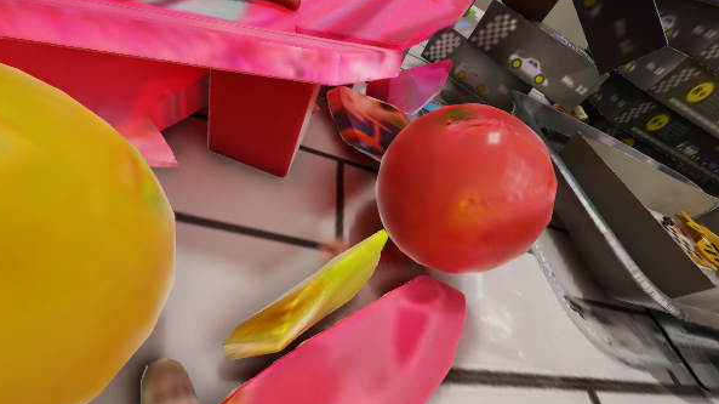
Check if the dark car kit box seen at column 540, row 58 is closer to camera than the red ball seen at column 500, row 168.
no
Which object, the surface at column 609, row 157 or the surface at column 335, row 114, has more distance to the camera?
the surface at column 609, row 157
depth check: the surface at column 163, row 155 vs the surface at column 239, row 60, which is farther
the surface at column 163, row 155
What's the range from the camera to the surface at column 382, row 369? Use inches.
approximately 3.3 inches
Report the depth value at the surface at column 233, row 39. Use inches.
approximately 2.4 inches
